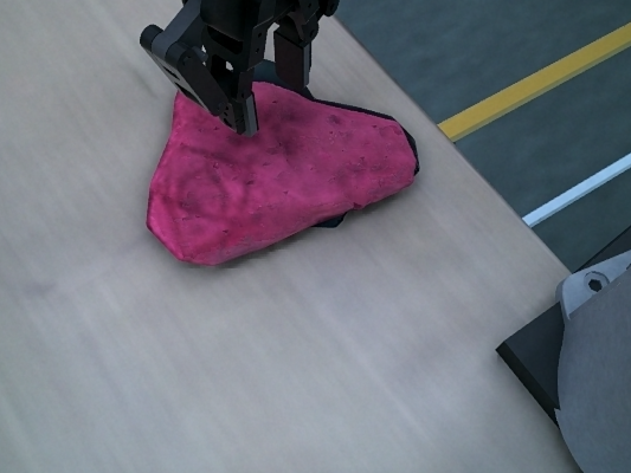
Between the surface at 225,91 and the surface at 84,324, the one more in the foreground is the surface at 225,91.
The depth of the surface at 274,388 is 41 cm.
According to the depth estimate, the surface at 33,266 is 43 cm from the camera.
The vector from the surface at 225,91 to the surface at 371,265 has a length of 15 cm.
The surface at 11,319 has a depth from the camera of 42 cm.
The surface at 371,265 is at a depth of 45 cm.
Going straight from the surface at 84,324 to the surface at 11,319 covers 4 cm.
